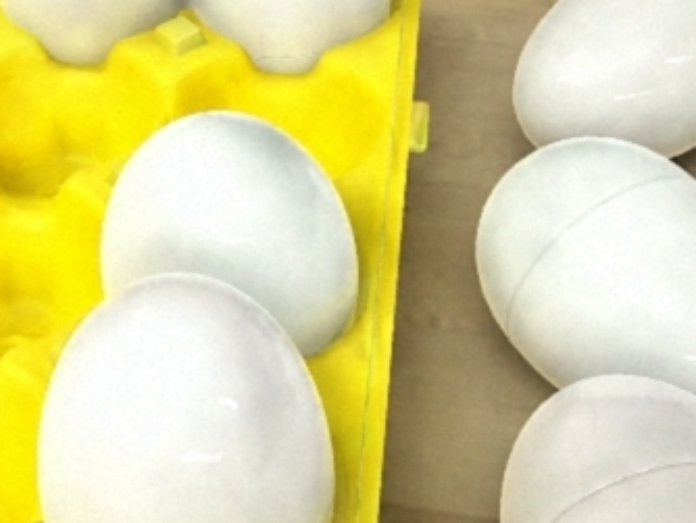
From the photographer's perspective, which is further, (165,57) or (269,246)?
(165,57)

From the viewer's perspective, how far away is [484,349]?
0.895 ft

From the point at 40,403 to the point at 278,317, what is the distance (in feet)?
0.137

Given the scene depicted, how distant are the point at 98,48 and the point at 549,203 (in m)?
0.108

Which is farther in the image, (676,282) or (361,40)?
(361,40)

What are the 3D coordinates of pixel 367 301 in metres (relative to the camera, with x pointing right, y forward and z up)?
(0.003, 0.234, -0.007)

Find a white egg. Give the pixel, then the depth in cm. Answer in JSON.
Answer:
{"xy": [136, 486], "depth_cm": 17.9}

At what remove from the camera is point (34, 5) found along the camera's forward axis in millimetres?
285

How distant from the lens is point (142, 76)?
0.944 ft

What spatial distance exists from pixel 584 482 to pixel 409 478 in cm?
5.5

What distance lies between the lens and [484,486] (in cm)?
24.7

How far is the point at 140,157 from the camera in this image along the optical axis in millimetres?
215

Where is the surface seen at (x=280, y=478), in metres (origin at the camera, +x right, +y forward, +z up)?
(-0.009, 0.185, -0.030)

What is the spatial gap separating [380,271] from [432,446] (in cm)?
3.8

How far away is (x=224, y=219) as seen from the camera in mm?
207

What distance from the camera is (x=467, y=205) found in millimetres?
305

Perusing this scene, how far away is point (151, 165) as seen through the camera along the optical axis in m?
0.211
